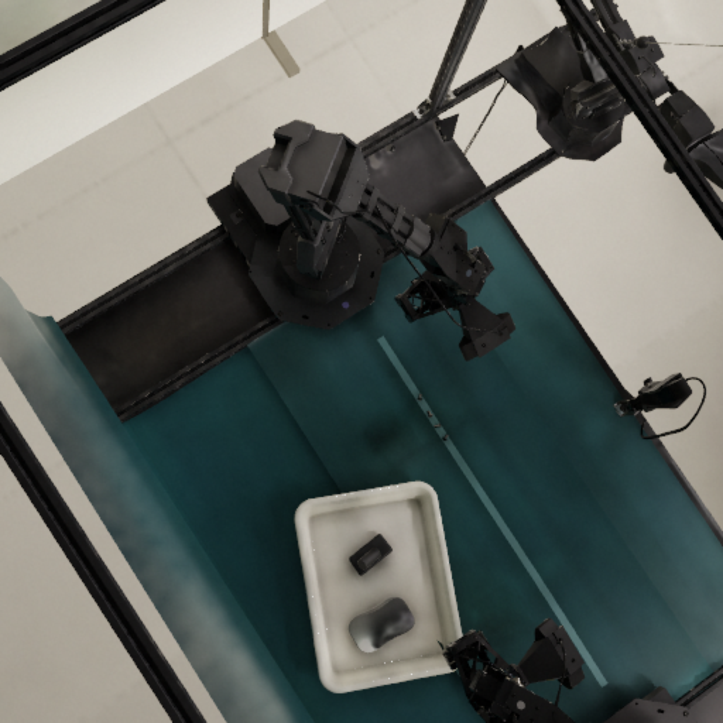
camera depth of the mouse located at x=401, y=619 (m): 1.70
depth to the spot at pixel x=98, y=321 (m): 1.77
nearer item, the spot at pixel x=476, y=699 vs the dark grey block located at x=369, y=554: spot at pixel x=476, y=699
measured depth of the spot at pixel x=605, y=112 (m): 1.79
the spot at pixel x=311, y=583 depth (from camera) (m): 1.69
